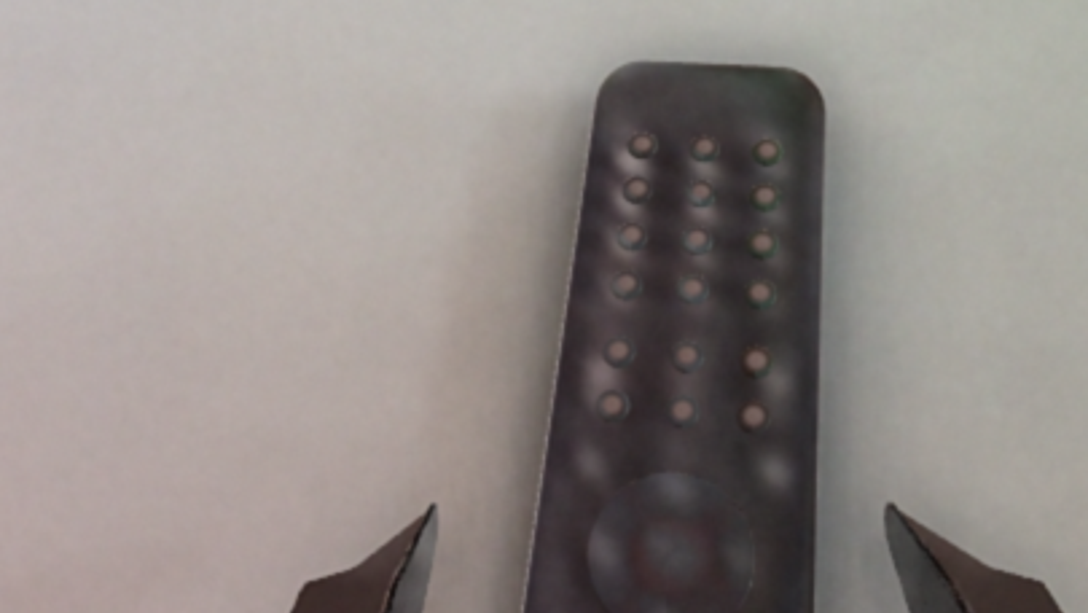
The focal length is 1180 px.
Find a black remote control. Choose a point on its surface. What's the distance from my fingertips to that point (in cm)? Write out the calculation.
Where the fingertips would meet: at (661, 512), depth ≈ 18.5 cm
Black remote control: at (659, 530), depth ≈ 19.0 cm
Forward = object depth - fingertip depth = 19.0 - 18.5 = 0.5 cm
Right of the fingertips ≈ 0.0 cm
Down from the fingertips ≈ 0.4 cm
Total distance = √(forward² + right² + down²) = √(0.5² + 0.0² + 0.4²) = 0.6 cm
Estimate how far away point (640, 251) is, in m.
0.217
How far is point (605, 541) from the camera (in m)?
0.190
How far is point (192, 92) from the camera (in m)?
0.267
